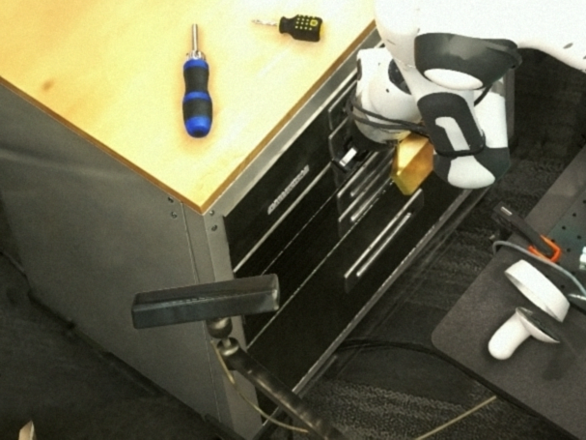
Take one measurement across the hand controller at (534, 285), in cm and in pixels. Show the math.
Real size ≈ 9.4 cm
Edge pixels: (512, 265), (565, 314)
Size in pixels = √((565 - 512)² + (314 - 265)²) = 72 px
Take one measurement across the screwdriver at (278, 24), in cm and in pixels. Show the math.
Real size ≈ 10.2 cm
Edge pixels: (251, 21), (323, 30)
Size in pixels = √((323 - 251)² + (30 - 21)²) = 73 px
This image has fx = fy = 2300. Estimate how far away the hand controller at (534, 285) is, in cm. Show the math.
Distance = focal length · real size / size in pixels = 2300 · 9.4 / 72 = 300.3 cm
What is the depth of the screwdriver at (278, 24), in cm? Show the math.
Distance = focal length · real size / size in pixels = 2300 · 10.2 / 73 = 321.4 cm
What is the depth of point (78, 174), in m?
3.215
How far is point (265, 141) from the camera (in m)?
3.074
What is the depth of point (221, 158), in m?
3.050
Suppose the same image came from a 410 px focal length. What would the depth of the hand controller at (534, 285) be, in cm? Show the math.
Distance = focal length · real size / size in pixels = 410 · 9.4 / 72 = 53.5 cm
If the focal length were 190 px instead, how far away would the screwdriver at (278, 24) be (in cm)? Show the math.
Distance = focal length · real size / size in pixels = 190 · 10.2 / 73 = 26.5 cm
